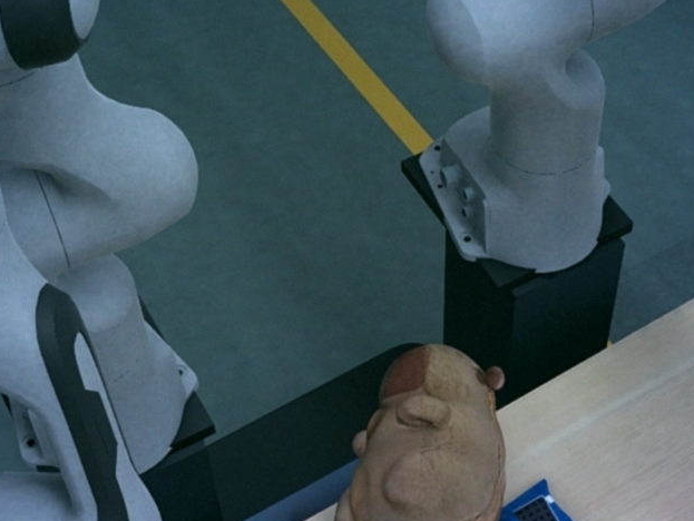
Query: Depth of the surface at column 478, row 207 from the viewer? (in meters)
Result: About 1.56 m.
Query: Estimate how far the brown capybara plush at column 450, row 401 lies from the surface at column 78, row 474 in the physical scene. (in meters)
Result: About 0.47 m.
Query: Out of the brown capybara plush at column 450, row 401 and the surface at column 60, row 372, which is closer in?
Result: The surface at column 60, row 372.
Query: Depth check: which is nearer the camera, the surface at column 651, row 453 or the surface at column 78, row 474?
Result: The surface at column 78, row 474.
Query: What depth would a depth sensor at the camera report for the surface at column 668, row 394? (in meters)
Result: About 1.48 m.
